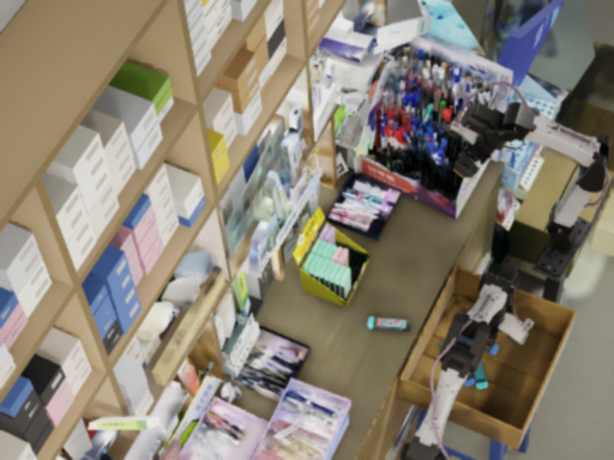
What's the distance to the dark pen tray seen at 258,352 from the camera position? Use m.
approximately 3.5 meters
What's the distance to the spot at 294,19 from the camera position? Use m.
approximately 3.1 meters
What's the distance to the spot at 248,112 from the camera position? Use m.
approximately 3.0 meters
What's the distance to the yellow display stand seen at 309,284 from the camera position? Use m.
approximately 3.6 meters
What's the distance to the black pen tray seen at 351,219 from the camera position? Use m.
approximately 3.7 meters
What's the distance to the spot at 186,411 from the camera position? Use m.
approximately 3.4 meters
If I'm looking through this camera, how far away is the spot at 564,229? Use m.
approximately 3.6 meters
